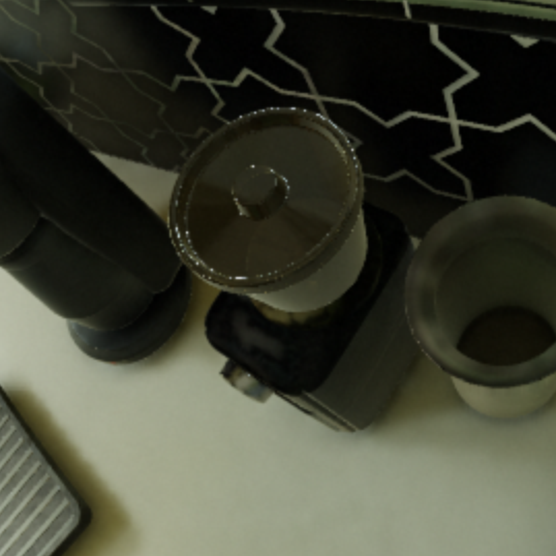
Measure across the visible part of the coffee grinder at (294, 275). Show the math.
Actual span ≈ 15.5 cm
Opposite edges: (211, 305), (408, 234)
Span in pixels = sqrt((408 - 211)^2 + (305 - 234)^2) = 209 px
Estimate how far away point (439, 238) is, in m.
0.40
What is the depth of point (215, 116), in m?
0.57
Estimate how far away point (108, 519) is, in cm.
59.4
